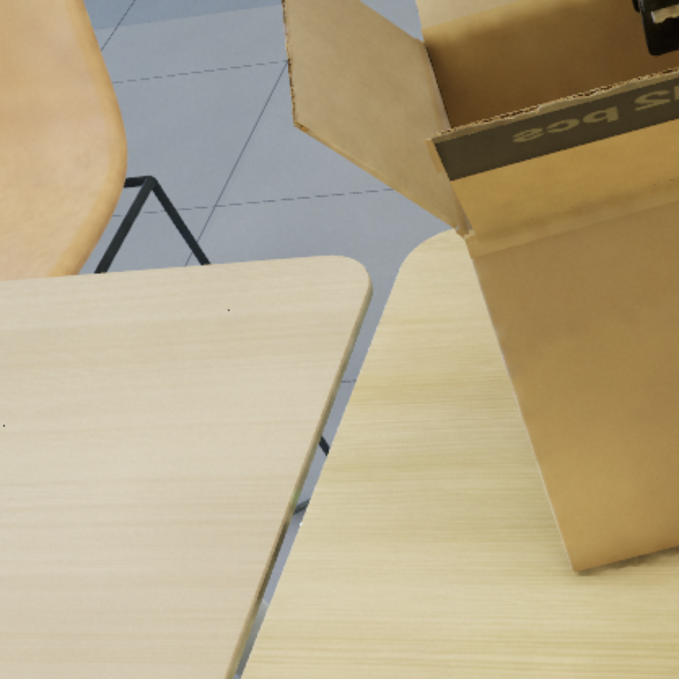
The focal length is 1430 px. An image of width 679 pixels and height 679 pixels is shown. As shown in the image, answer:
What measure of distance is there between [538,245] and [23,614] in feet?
1.58

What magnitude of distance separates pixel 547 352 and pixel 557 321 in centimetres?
2.1

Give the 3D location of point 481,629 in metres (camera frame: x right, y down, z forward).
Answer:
(0.086, 0.175, 0.854)

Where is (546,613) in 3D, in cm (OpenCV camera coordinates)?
(12.4, 16.5, 84.7)

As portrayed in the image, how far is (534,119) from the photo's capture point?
603 mm

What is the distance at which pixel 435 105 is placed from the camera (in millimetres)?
800

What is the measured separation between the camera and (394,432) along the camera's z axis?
101.2 cm

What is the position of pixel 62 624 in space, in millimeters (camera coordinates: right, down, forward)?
(-183, 191, 971)

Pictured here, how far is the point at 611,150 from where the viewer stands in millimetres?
640

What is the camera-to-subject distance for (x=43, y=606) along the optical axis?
0.99 meters

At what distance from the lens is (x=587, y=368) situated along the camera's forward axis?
75.6cm

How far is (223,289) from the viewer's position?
121.0 centimetres

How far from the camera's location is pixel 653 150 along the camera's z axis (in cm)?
64.8

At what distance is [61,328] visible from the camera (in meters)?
1.24
